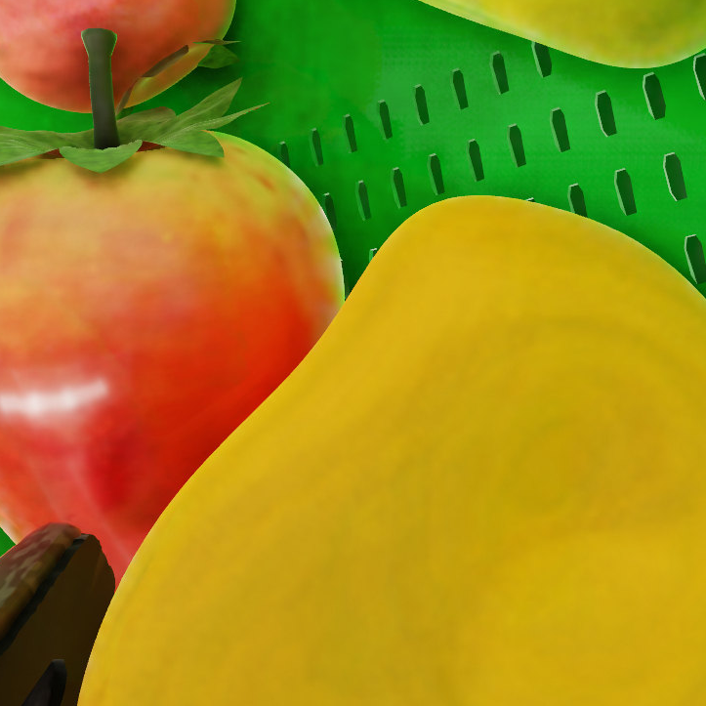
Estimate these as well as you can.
Quick sanity check: is the surface at [245, 71] closer than 4.5 centimeters to the end effector tips? no
what sideways move puts the gripper in line with the surface at [311, 242], in cm? Roughly is fine. Count right as positive. -2
I need to center on the surface at [40, 363]. Shift left or right? left
What forward distance along the gripper's axis separates the fingertips from the surface at [311, 242], in cm? Roughly is fine. 3
